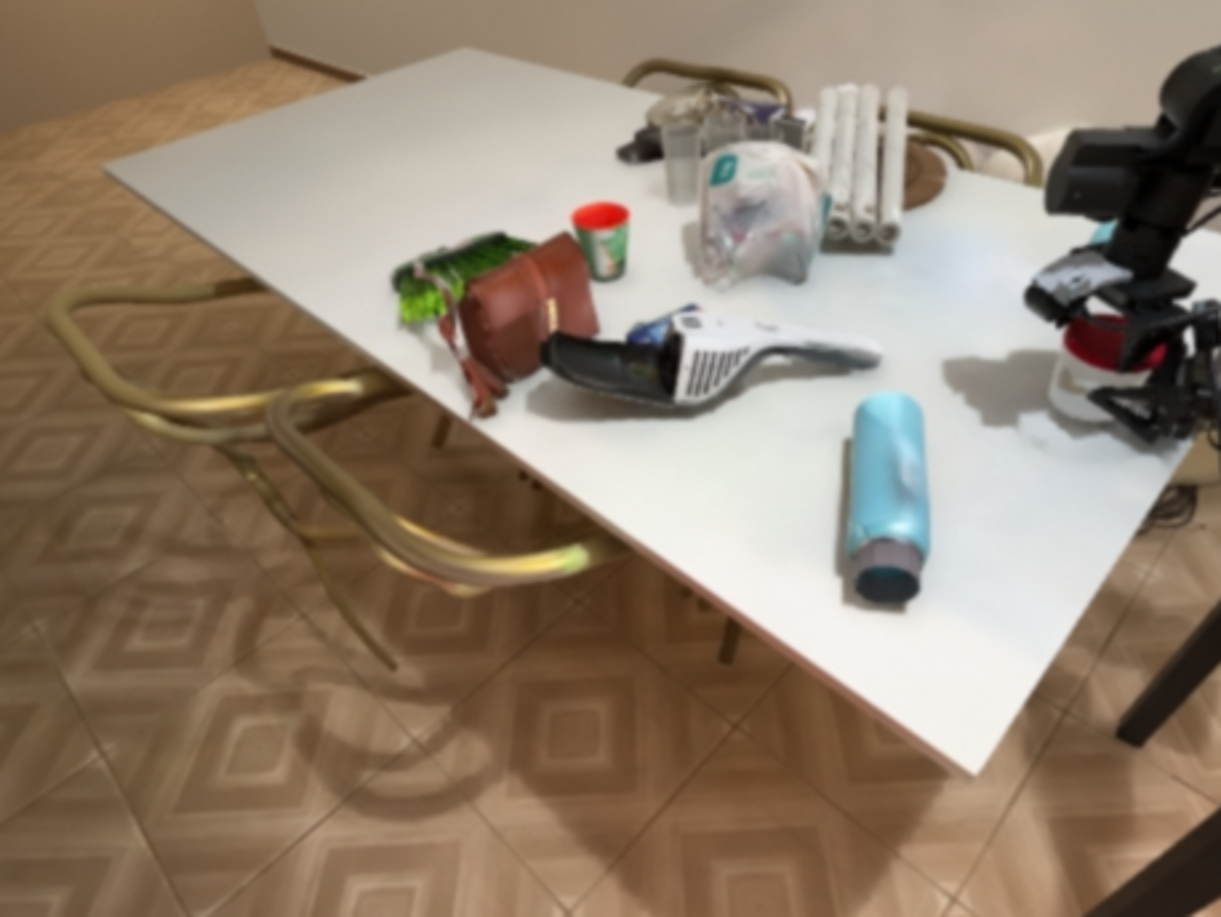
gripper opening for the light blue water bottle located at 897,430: 7.1cm
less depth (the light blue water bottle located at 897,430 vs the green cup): the light blue water bottle
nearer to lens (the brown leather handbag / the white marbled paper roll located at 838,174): the brown leather handbag
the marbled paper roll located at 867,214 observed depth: 110.8cm
